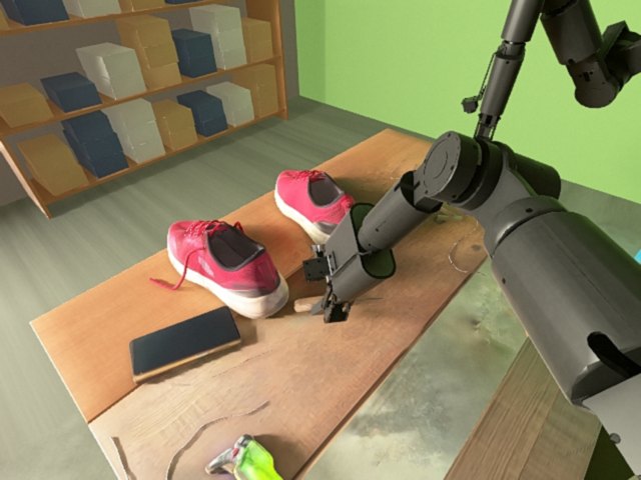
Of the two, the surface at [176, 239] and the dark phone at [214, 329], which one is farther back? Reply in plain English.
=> Of the surface at [176, 239] and the dark phone at [214, 329], the one sitting further away is the surface at [176, 239].
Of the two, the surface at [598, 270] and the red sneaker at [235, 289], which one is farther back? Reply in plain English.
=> Of the surface at [598, 270] and the red sneaker at [235, 289], the one sitting further away is the red sneaker at [235, 289].
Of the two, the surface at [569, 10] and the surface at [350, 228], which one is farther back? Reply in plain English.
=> Of the surface at [569, 10] and the surface at [350, 228], the one sitting further away is the surface at [569, 10].
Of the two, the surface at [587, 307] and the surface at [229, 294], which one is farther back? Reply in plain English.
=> Of the surface at [587, 307] and the surface at [229, 294], the one sitting further away is the surface at [229, 294].
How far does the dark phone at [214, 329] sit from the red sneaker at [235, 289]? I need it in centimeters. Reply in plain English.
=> The estimated distance from the dark phone at [214, 329] to the red sneaker at [235, 289] is 7.0 centimetres.
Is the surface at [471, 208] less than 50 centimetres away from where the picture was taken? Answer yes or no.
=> Yes
